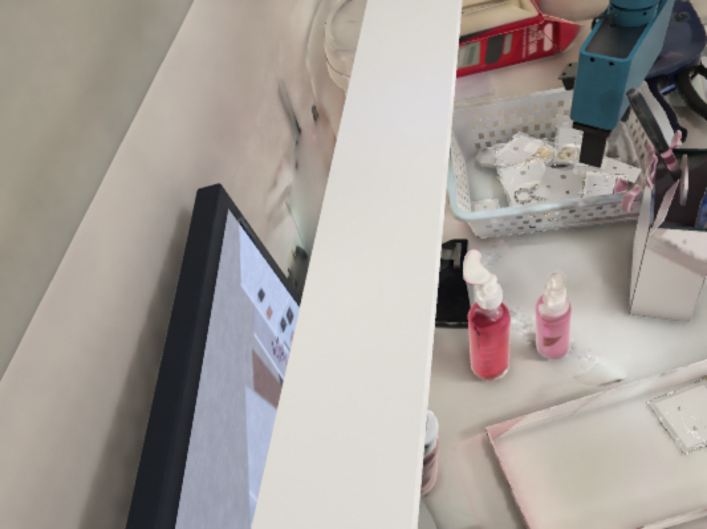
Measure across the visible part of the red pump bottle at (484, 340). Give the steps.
Actual size: about 3.8 cm
Endpoints: (469, 340), (510, 340)
Size in pixels = 510 - 469 = 41 px
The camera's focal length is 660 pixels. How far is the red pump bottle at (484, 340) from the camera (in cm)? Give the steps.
Depth = focal length * actual size / size in pixels = 660 * 3.8 / 41 = 61.2 cm
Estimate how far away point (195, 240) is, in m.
0.481
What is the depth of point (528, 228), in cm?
79.0
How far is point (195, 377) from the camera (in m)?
0.418
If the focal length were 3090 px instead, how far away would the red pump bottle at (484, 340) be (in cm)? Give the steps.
Depth = focal length * actual size / size in pixels = 3090 * 3.8 / 41 = 286.4 cm
